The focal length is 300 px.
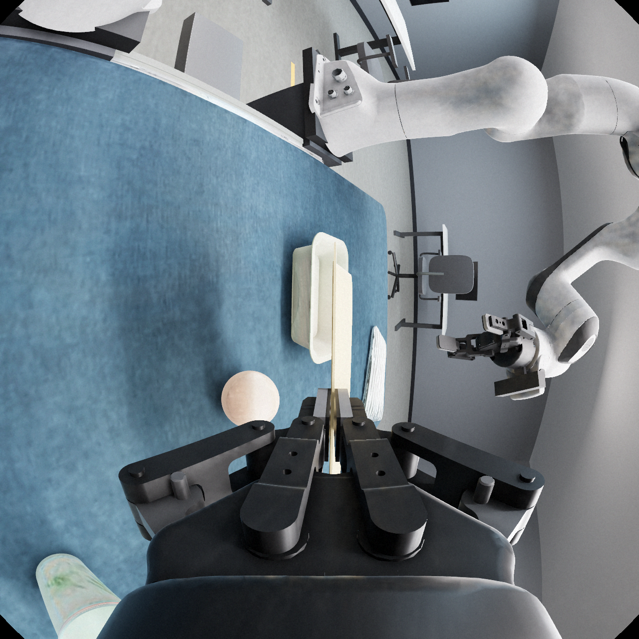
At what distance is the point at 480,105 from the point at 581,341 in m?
0.412

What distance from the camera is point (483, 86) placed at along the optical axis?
28.5 centimetres

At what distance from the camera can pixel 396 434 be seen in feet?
0.324

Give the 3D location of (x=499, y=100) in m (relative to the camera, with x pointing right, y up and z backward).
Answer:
(0.246, 0.299, -0.279)

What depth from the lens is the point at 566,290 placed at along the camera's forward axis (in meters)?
0.413

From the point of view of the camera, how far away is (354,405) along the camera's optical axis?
0.137 meters

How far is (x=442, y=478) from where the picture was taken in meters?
0.082

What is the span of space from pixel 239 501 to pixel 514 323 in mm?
397

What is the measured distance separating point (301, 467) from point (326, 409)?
5.2 centimetres

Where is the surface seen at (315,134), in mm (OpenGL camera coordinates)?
(-7, 309, -433)

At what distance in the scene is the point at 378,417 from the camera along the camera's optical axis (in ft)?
2.913

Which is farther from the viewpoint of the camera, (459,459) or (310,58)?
(310,58)

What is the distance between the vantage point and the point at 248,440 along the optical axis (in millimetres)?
94

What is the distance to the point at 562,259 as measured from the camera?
0.437m

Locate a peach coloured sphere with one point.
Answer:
[263, 394]

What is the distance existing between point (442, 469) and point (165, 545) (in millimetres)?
81

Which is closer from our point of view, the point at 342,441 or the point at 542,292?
the point at 342,441

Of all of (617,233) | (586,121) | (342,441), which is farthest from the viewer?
(617,233)
